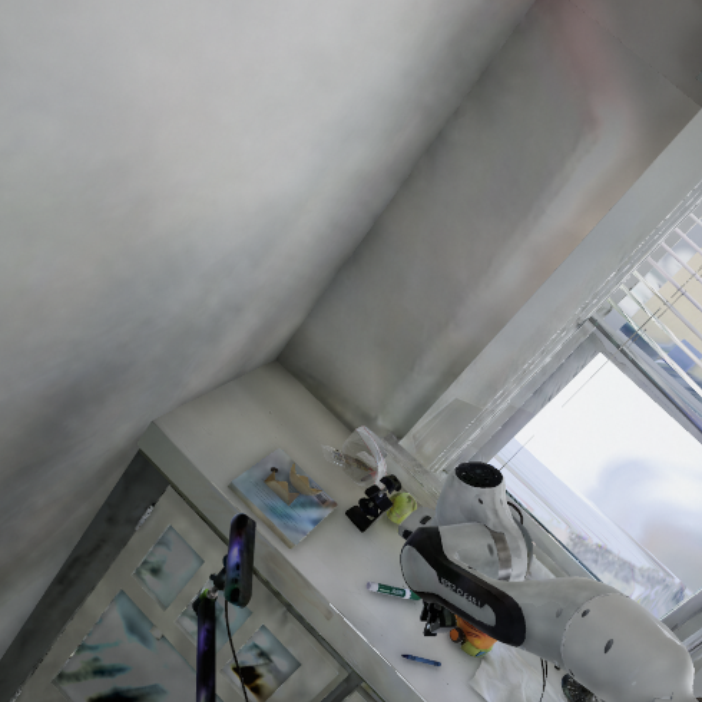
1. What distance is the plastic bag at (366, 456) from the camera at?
173 cm.
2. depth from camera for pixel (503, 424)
180 cm.
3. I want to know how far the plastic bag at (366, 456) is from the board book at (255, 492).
27 cm.
